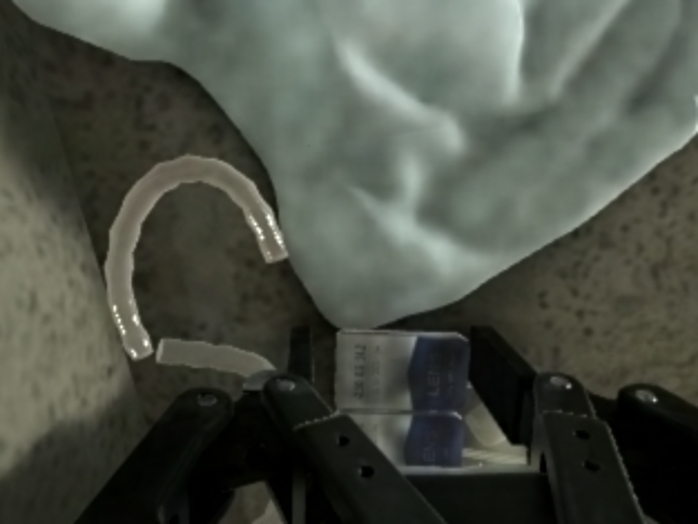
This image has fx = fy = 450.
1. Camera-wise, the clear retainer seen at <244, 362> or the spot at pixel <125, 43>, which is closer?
spot at pixel <125, 43>
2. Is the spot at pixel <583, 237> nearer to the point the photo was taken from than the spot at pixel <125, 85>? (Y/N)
N
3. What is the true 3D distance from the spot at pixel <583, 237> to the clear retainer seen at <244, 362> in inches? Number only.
5.0
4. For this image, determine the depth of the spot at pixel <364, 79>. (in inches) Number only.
4.0
